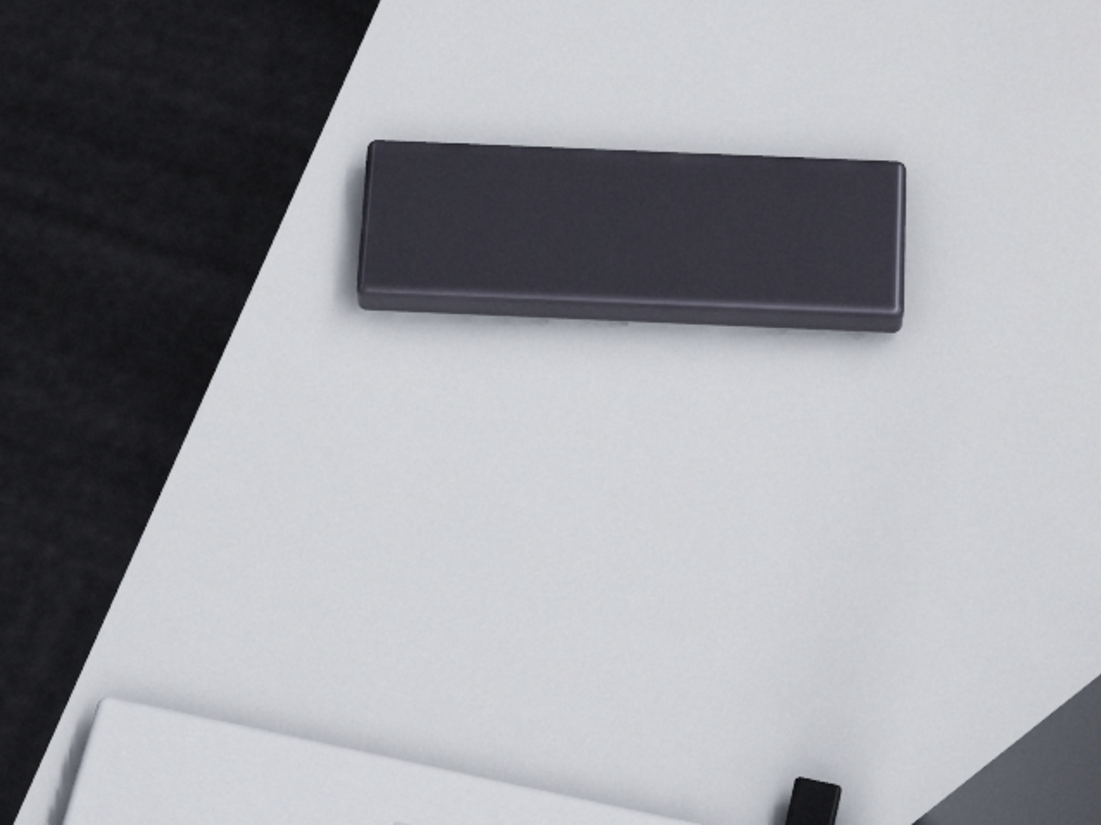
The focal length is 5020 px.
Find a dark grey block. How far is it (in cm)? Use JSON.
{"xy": [539, 245], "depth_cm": 143.6}
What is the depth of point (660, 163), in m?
1.447
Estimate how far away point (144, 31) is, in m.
2.379
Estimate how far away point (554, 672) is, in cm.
138.5
